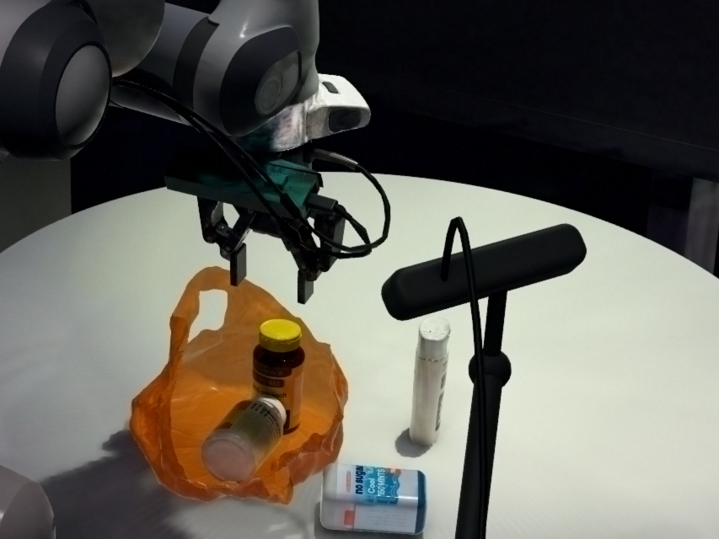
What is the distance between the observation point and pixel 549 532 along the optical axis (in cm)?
219.6

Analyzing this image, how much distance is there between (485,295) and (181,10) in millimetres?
401

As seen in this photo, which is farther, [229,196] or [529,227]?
[529,227]

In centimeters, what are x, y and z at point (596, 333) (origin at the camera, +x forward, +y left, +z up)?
(253.8, -25.2, -6.8)

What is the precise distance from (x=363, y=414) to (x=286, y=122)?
1.265ft

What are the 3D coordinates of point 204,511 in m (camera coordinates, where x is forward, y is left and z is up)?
(2.189, 0.142, -0.222)

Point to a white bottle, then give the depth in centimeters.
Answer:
[240, 461], 220.9 centimeters

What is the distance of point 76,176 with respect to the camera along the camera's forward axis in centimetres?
380.3

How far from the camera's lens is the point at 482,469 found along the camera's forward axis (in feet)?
5.51

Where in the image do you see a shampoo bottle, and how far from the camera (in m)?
[430, 400], 2.291 m

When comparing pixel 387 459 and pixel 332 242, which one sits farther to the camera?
pixel 387 459

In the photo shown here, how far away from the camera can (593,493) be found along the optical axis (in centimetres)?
225.9

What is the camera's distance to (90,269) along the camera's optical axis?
2.59m

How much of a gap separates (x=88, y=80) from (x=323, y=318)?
94.1cm

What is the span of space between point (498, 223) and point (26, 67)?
122.7cm

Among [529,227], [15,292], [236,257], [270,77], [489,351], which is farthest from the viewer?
[529,227]

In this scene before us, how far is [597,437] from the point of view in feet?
7.71

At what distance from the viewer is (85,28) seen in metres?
1.62

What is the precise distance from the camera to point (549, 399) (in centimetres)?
240.8

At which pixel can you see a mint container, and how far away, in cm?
[407,509], 215.7 cm
